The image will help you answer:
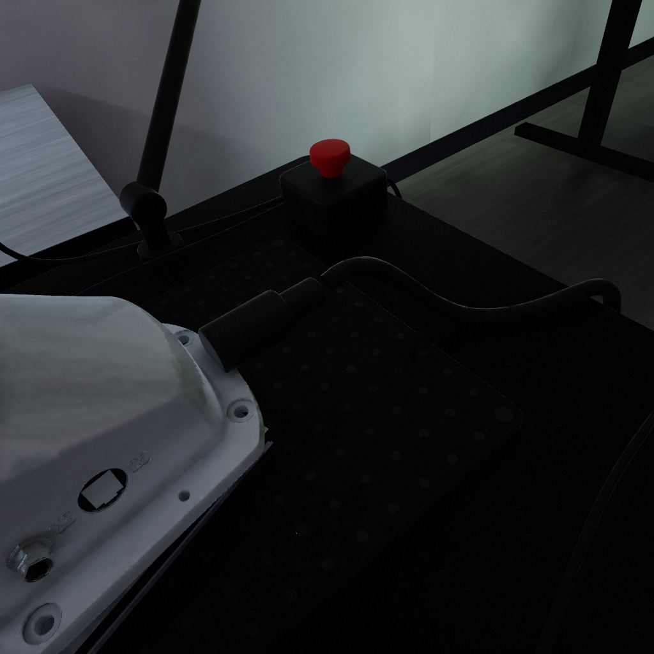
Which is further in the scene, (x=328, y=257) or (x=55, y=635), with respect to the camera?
(x=328, y=257)

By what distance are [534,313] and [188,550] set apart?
30.9 centimetres

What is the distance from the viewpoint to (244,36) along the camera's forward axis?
1397mm

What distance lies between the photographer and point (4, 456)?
0.196 metres

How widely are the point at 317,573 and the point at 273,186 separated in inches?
18.26

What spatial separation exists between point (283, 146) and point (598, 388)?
1483 millimetres

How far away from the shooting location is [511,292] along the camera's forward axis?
0.446 m

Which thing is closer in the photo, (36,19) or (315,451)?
(315,451)

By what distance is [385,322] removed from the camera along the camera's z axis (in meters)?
0.416

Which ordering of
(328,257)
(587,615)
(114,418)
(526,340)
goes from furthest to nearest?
(328,257), (526,340), (587,615), (114,418)

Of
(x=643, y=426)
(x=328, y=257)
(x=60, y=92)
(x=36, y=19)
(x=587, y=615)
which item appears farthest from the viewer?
(x=60, y=92)

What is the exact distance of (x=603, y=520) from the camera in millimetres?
300

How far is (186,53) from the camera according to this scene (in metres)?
0.550

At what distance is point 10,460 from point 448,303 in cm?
31.2

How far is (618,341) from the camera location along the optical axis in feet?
1.296

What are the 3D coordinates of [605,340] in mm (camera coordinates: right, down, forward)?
(219, 11, 397)

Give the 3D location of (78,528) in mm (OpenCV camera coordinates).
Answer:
(-115, 94, 235)

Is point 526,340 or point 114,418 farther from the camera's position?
point 526,340

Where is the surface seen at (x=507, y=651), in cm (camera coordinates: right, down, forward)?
(9.3, 16.7, 26.0)

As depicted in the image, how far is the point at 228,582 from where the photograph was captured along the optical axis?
0.284 meters

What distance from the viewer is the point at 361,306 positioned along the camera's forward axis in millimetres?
432

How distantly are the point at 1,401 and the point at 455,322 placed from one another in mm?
331

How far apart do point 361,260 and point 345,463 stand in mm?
140
